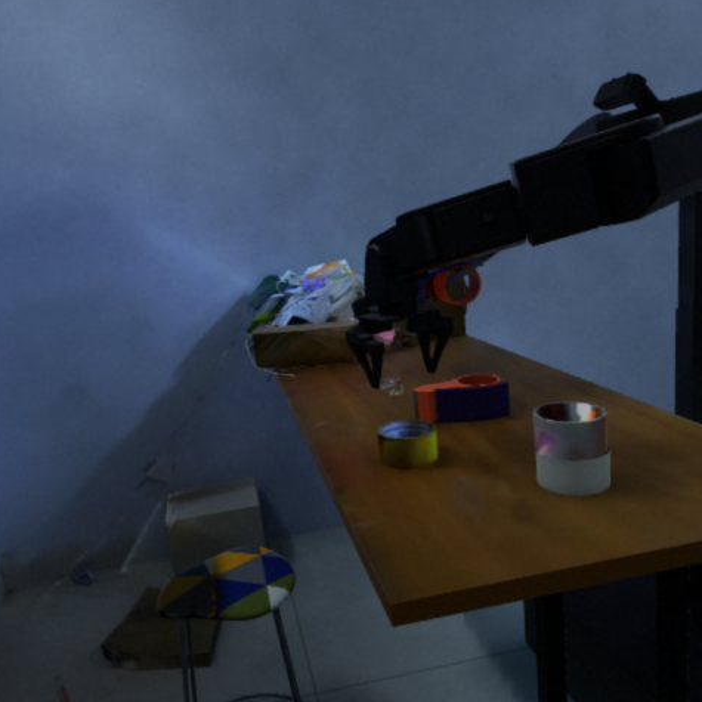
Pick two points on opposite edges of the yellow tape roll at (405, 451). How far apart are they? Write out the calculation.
Actual span ~ 8.5 cm
Edge pixels: (378, 446), (437, 442)
Span in pixels = sqrt((437 - 378)**2 + (446 - 442)**2) = 59 px
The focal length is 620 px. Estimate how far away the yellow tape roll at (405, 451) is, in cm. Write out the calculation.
Distance from the camera = focal length * actual span / span in pixels = 620 * 8.5 / 59 = 89.3 cm
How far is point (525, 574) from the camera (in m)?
0.609
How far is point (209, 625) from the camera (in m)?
1.767
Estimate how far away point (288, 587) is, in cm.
122.4
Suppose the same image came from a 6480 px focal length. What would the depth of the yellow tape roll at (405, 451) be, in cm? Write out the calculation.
Distance from the camera = focal length * actual span / span in pixels = 6480 * 8.5 / 59 = 933.6 cm
